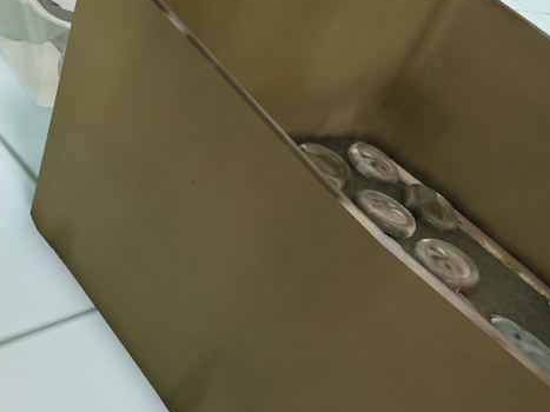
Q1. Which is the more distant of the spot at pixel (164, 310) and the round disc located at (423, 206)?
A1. The round disc located at (423, 206).

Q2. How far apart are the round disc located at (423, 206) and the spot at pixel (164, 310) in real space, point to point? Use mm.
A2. 246 millimetres.

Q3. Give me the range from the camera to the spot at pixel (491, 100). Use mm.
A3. 434 millimetres.

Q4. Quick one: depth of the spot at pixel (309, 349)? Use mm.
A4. 187 millimetres.

